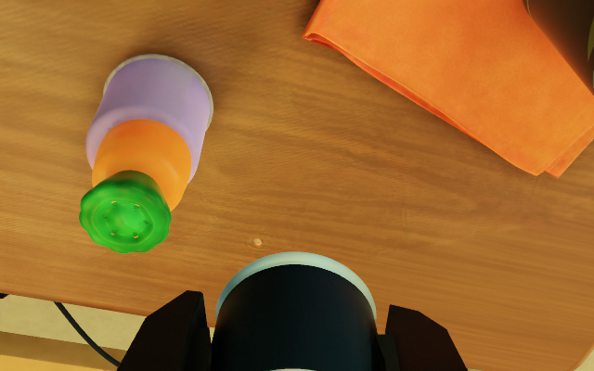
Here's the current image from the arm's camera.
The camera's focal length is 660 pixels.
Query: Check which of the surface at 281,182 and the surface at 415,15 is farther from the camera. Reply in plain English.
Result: Looks like the surface at 281,182.
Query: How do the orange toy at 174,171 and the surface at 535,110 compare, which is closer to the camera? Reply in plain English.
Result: Going with the orange toy at 174,171.
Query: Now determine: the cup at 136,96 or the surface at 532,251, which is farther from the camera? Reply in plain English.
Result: The surface at 532,251 is more distant.
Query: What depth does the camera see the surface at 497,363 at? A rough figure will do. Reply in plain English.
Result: Its depth is about 0.41 m.
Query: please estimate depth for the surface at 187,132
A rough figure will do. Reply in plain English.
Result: I'd say 0.26 m.
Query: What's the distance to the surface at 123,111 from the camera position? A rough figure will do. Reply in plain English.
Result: About 0.25 m from the camera.
